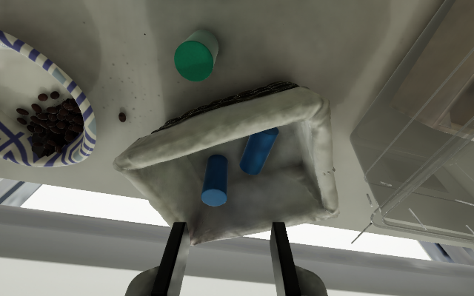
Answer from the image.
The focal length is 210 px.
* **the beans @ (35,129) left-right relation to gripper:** left
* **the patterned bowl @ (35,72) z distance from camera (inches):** 8
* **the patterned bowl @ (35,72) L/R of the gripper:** left
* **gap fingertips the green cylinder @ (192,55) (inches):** 5
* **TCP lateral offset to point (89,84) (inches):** left 6
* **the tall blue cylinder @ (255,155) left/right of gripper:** right
